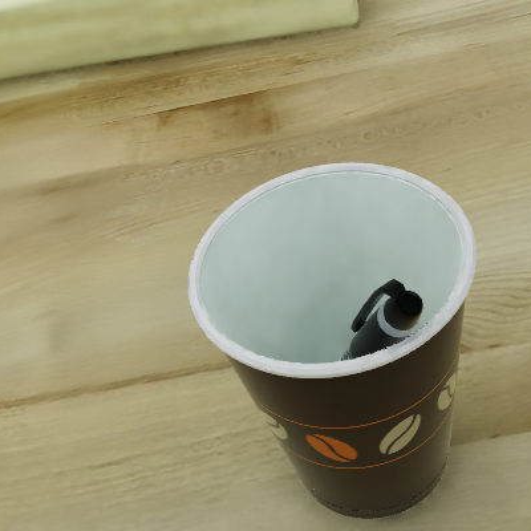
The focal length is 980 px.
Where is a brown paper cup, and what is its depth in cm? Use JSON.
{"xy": [244, 279], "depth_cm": 33.8}
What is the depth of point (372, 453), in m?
0.32
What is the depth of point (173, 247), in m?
0.48
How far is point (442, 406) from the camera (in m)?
0.32
